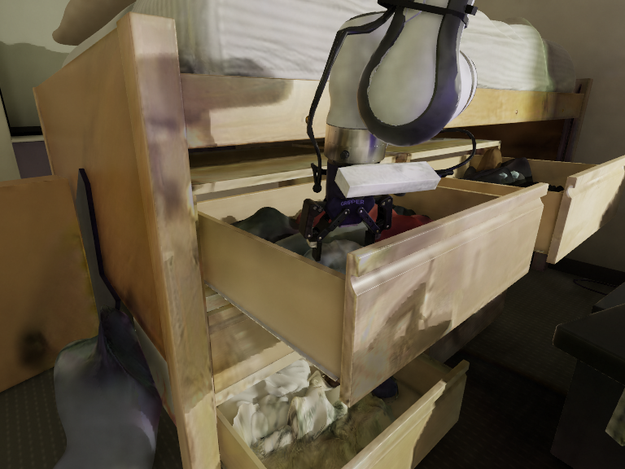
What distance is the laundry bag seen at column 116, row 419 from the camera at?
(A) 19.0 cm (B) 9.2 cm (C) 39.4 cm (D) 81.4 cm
D
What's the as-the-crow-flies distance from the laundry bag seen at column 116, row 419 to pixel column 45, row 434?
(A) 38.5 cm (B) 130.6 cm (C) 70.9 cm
A
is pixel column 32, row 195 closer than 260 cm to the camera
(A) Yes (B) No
A
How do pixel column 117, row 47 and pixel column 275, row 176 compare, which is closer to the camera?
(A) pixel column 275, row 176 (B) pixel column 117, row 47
B
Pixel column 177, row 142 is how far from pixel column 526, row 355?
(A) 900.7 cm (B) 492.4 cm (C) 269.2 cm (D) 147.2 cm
D
